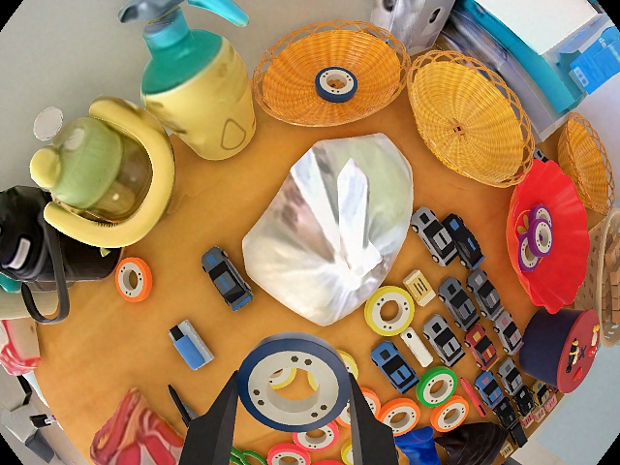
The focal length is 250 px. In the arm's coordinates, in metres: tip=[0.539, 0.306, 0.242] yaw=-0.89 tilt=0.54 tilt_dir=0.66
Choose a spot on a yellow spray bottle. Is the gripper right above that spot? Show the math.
Yellow spray bottle: pixel (210, 88)
Where the gripper would land: (301, 313)
Error right in the image ≈ -0.066 m
Error up in the image ≈ 0.179 m
Image right, in the arm's axes = (cos(yaw), sin(yaw)) = (cos(-0.89), sin(-0.89)) = (0.629, -0.777)
Image up, in the arm's axes = (-sin(yaw), cos(yaw)) = (0.777, 0.629)
Move = error right * image right + error up * image up = -0.066 * (0.629, -0.777) + 0.179 * (0.777, 0.629) = (0.098, 0.164) m
New position = tip + move = (0.539, 0.306) + (0.098, 0.164) = (0.637, 0.470) m
Length of the move = sqrt(0.098^2 + 0.164^2) = 0.191 m
Lined up (within 0.02 m)? 0.191 >= 0.02, so no
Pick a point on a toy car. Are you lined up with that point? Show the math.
Toy car: pixel (433, 234)
Where the gripper would land: (301, 313)
Error right in the image ≈ 0.138 m
Error up in the image ≈ 0.079 m
Image right, in the arm's axes = (cos(yaw), sin(yaw)) = (cos(-0.89), sin(-0.89)) = (0.629, -0.777)
Image up, in the arm's axes = (-sin(yaw), cos(yaw)) = (0.777, 0.629)
Move = error right * image right + error up * image up = 0.138 * (0.629, -0.777) + 0.079 * (0.777, 0.629) = (0.148, -0.058) m
New position = tip + move = (0.539, 0.306) + (0.148, -0.058) = (0.687, 0.248) m
Length of the move = sqrt(0.148^2 + (-0.058)^2) = 0.159 m
Lined up (within 0.02 m)? 0.159 >= 0.02, so no
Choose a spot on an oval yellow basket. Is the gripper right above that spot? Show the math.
Oval yellow basket: pixel (292, 82)
Where the gripper would land: (301, 313)
Error right in the image ≈ -0.012 m
Error up in the image ≈ 0.270 m
Image right, in the arm's axes = (cos(yaw), sin(yaw)) = (cos(-0.89), sin(-0.89)) = (0.629, -0.777)
Image up, in the arm's axes = (-sin(yaw), cos(yaw)) = (0.777, 0.629)
Move = error right * image right + error up * image up = -0.012 * (0.629, -0.777) + 0.270 * (0.777, 0.629) = (0.202, 0.179) m
New position = tip + move = (0.539, 0.306) + (0.202, 0.179) = (0.741, 0.485) m
Length of the move = sqrt(0.202^2 + 0.179^2) = 0.270 m
Lined up (within 0.02 m)? 0.270 >= 0.02, so no
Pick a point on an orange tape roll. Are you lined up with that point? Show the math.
Orange tape roll: pixel (127, 267)
Where the gripper would land: (301, 313)
Error right in the image ≈ -0.205 m
Error up in the image ≈ 0.041 m
Image right, in the arm's axes = (cos(yaw), sin(yaw)) = (cos(-0.89), sin(-0.89)) = (0.629, -0.777)
Image up, in the arm's axes = (-sin(yaw), cos(yaw)) = (0.777, 0.629)
Move = error right * image right + error up * image up = -0.205 * (0.629, -0.777) + 0.041 * (0.777, 0.629) = (-0.097, 0.185) m
New position = tip + move = (0.539, 0.306) + (-0.097, 0.185) = (0.442, 0.491) m
Length of the move = sqrt((-0.097)^2 + 0.185^2) = 0.209 m
Lined up (within 0.02 m)? 0.209 >= 0.02, so no
